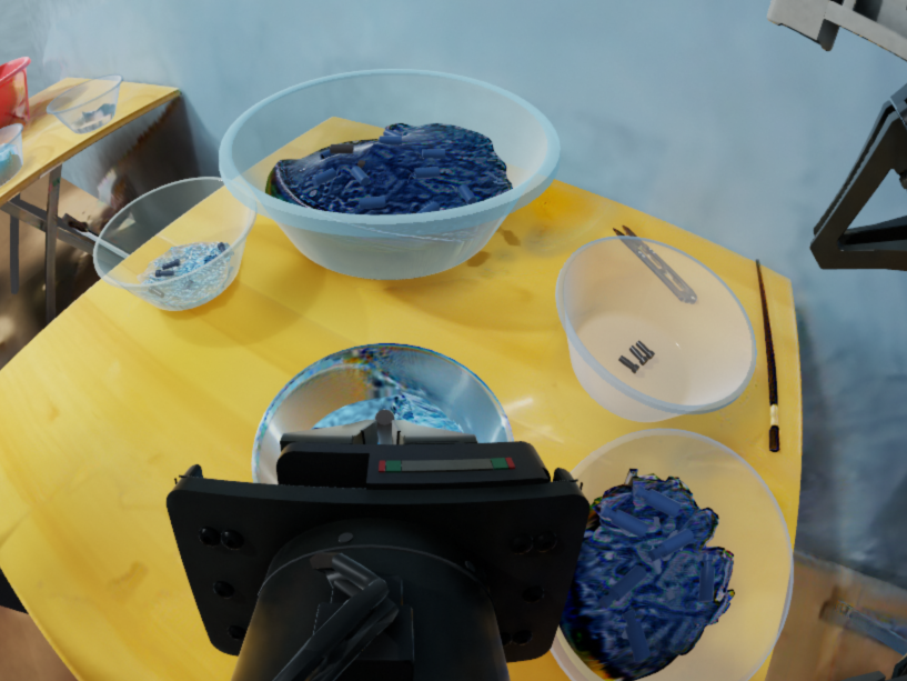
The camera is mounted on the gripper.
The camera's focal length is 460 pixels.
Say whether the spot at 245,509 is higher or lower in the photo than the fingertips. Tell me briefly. In the photo, the spot at 245,509 appears lower than the fingertips.
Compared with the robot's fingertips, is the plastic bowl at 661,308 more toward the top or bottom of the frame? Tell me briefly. The plastic bowl at 661,308 is closer to the top edge than the robot's fingertips.
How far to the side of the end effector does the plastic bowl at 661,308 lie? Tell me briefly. 213mm right or so.
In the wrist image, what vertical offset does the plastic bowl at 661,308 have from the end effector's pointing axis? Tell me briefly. Move 30mm up.
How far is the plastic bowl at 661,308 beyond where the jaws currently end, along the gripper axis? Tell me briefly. I'd say 131mm.
